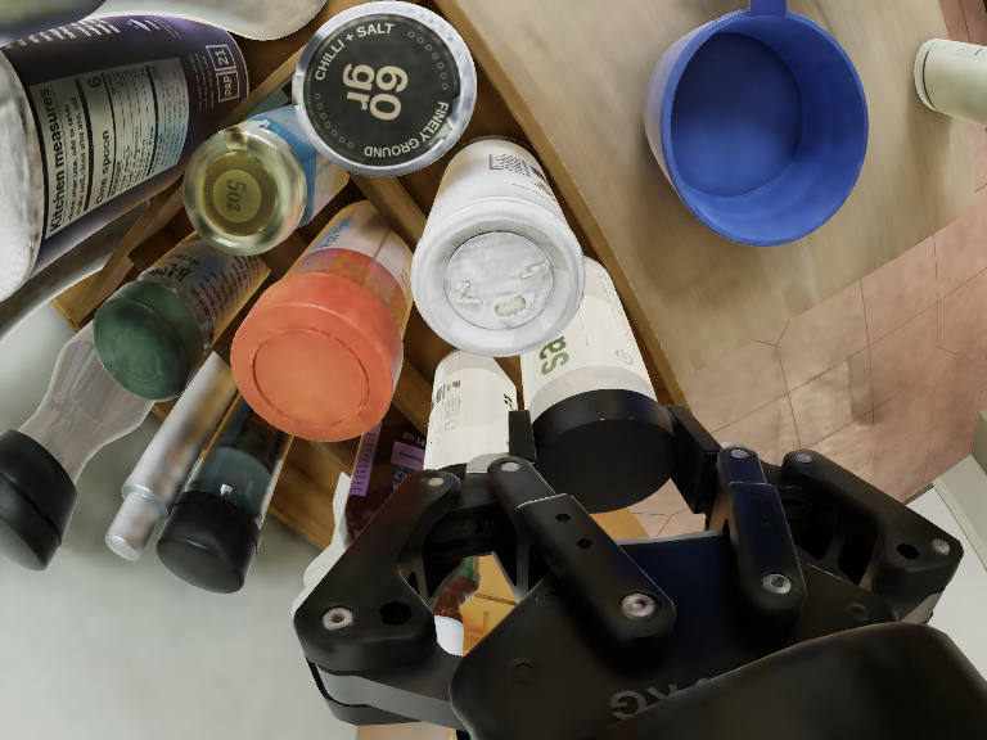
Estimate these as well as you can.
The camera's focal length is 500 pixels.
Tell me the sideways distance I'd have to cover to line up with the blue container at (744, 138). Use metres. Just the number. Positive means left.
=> -0.093
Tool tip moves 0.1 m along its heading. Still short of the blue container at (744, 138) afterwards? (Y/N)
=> N
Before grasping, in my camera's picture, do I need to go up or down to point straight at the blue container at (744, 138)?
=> up
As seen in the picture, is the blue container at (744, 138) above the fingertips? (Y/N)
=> Y
